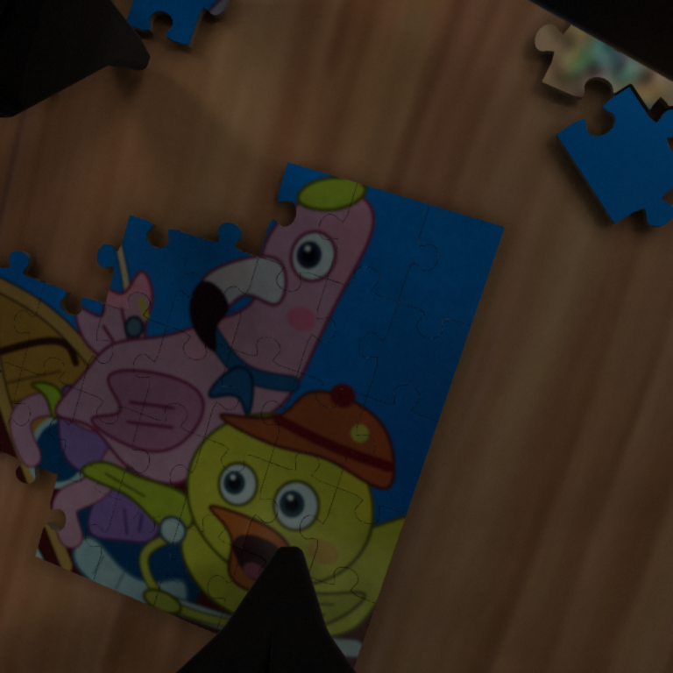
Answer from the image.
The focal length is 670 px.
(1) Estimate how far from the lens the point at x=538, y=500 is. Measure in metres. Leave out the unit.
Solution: 0.13
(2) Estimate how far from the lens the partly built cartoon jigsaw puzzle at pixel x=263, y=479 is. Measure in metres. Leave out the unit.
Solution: 0.14
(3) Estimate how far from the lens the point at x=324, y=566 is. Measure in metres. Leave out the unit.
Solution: 0.14
